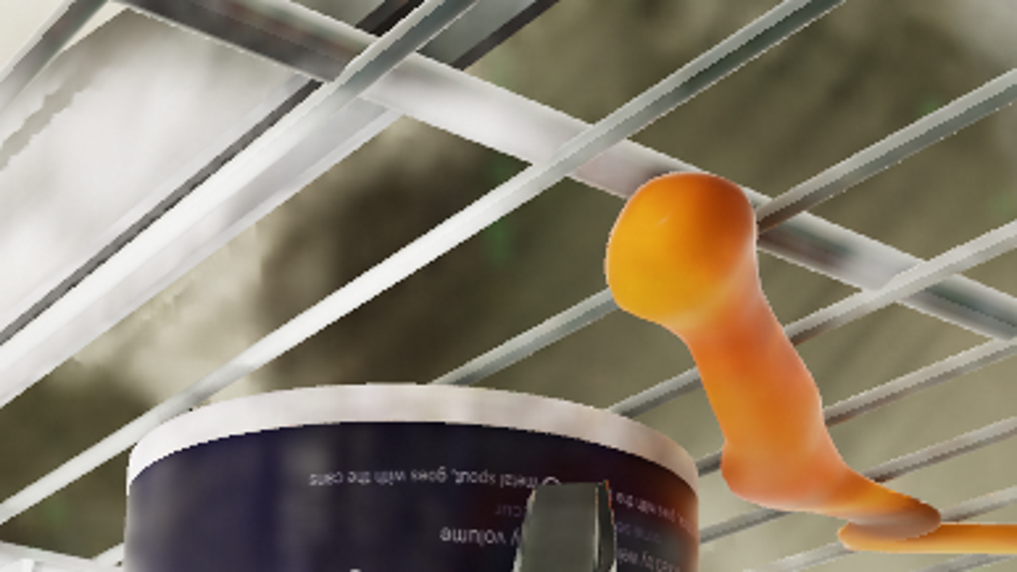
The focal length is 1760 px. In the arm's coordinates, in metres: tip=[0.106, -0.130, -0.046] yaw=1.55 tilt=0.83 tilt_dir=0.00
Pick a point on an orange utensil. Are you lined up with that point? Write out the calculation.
Orange utensil: pixel (654, 243)
Going straight down, the gripper lands at: (876, 168)
Gap right in the image ≈ -0.023 m
Gap up in the image ≈ 0.001 m
Image right, in the arm's axes = (cos(yaw), sin(yaw)) = (cos(1.55), sin(1.55)) = (0.021, 1.000)
Image up, in the arm's axes = (-sin(yaw), cos(yaw)) = (-1.000, 0.021)
Move = gap right × image right + gap up × image up = -0.023 × (0.021, 1.000) + 0.001 × (-1.000, 0.021) = (-0.001, -0.023) m
Target = tip + move = (0.106, -0.130) + (-0.001, -0.023) = (0.105, -0.153) m
Distance to move = √((-0.001)² + (-0.023)²) = 0.023 m
Lined up (within 0.02 m)? 0.023 ≥ 0.02, so no
